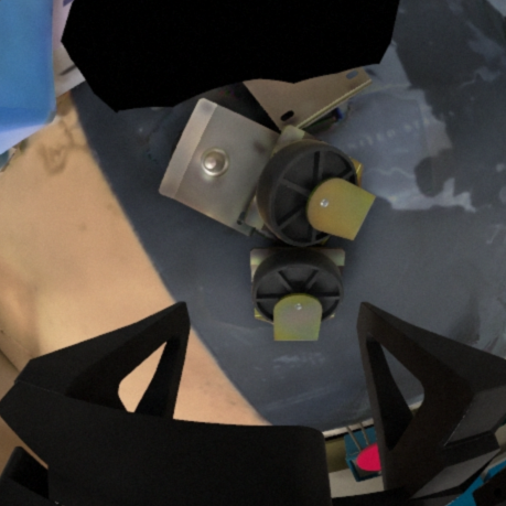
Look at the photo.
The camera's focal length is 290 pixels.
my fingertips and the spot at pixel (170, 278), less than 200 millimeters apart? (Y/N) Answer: Y
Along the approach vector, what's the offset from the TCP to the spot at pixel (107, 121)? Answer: Approximately 64 millimeters
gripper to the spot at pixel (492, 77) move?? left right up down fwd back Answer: Right by 141 millimeters / up by 126 millimeters / forward by 65 millimeters
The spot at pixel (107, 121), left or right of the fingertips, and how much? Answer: Left by 101 millimeters
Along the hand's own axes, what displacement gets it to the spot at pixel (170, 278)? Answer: Left by 67 millimeters / down by 14 millimeters / forward by 53 millimeters
